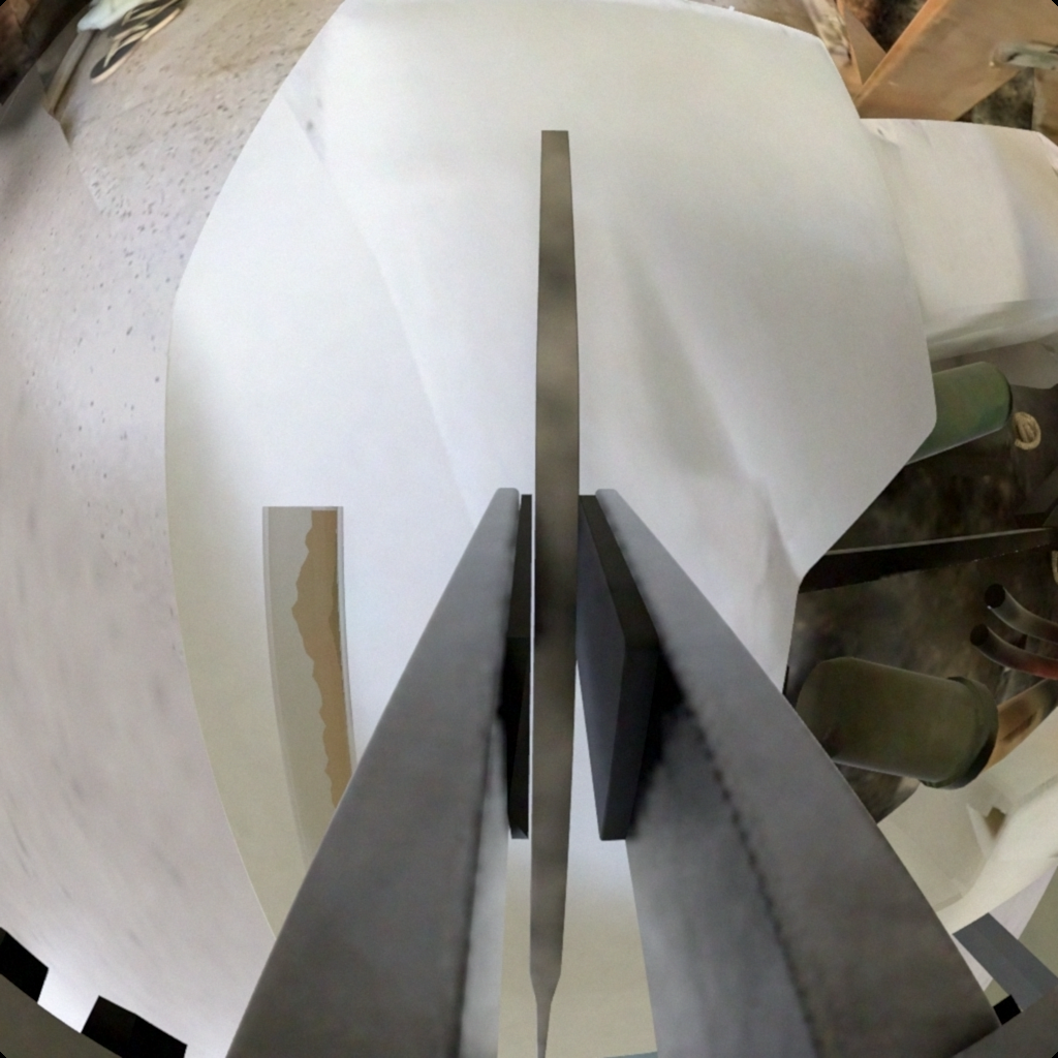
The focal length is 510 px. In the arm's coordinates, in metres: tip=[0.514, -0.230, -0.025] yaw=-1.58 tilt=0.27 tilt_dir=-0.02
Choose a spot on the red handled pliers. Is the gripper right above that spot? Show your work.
Red handled pliers: pixel (984, 635)
Spot straight below the gripper: (550, 554)
Gap right in the image: about 0.232 m
Gap up in the image: about -0.051 m
Image right, in the arm's axes = (cos(yaw), sin(yaw)) = (cos(-1.58), sin(-1.58)) = (-0.009, -1.000)
Image up, in the arm's axes = (-sin(yaw), cos(yaw)) = (1.000, -0.009)
Move = gap right * image right + gap up * image up = 0.232 * (-0.009, -1.000) + (-0.051) * (1.000, -0.009) = (-0.053, -0.232) m
Target = tip + move = (0.514, -0.230) + (-0.053, -0.232) = (0.461, -0.462) m
Length of the move = sqrt((-0.053)^2 + (-0.232)^2) = 0.238 m
Lined up (within 0.02 m)? 0.238 >= 0.02, so no
